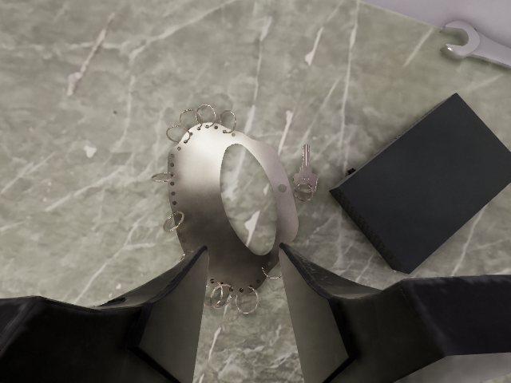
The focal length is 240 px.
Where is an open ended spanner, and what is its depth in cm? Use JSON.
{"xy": [494, 53], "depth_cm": 26.6}
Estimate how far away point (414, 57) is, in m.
0.27
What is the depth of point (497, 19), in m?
0.26
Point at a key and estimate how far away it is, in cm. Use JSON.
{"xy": [304, 177], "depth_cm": 23.9}
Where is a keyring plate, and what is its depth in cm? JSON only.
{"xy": [226, 262], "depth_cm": 22.3}
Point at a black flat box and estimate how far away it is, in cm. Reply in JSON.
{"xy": [442, 177], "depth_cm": 22.2}
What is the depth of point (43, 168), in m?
0.23
